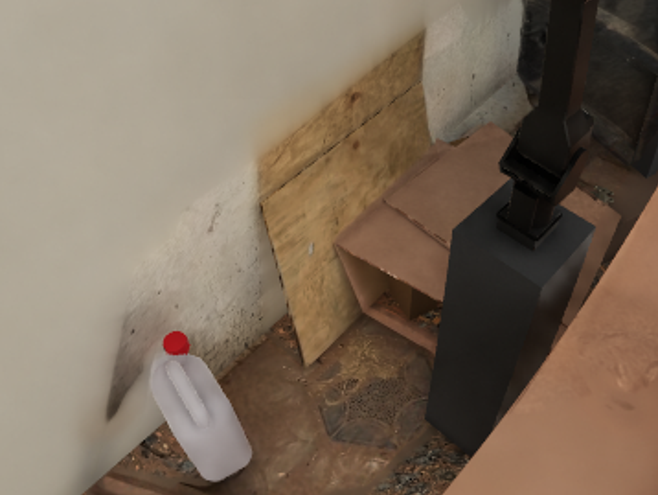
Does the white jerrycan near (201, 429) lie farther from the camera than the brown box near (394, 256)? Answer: No.
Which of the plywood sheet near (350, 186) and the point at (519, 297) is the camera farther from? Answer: plywood sheet near (350, 186)
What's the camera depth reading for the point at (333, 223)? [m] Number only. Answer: 1.3
